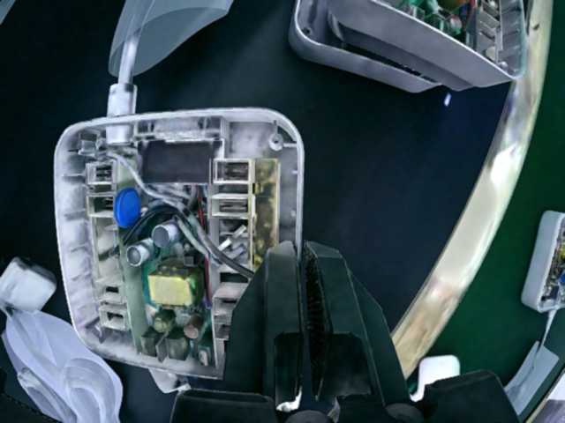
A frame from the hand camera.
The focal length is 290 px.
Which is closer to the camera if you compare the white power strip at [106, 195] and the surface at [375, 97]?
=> The white power strip at [106, 195].
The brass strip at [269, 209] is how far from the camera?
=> 105 millimetres.
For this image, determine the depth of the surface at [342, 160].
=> 171 millimetres.
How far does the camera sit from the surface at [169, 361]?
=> 107 millimetres.
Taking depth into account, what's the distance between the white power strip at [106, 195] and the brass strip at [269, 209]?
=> 62 millimetres.
